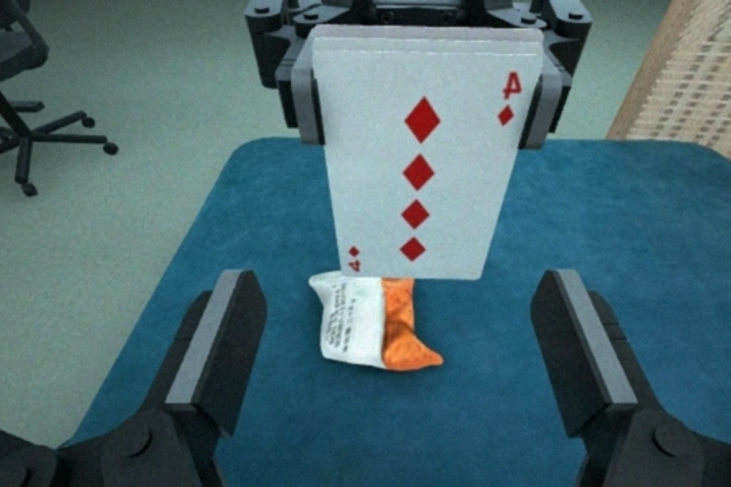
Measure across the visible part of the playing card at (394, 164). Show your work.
Physical span: about 5.7 cm
Endpoints: (326, 163), (512, 167)
Span in the image = sqrt((512 - 326)^2 + (167 - 163)^2) = 186 px
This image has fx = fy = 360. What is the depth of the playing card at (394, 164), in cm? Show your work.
Distance = focal length * physical span / span in the image = 360 * 5.7 / 186 = 11.0 cm
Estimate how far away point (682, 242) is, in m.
0.401
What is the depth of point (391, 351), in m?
0.285
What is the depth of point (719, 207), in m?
0.444
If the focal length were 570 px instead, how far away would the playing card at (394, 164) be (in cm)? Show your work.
Distance = focal length * physical span / span in the image = 570 * 5.7 / 186 = 17.5 cm
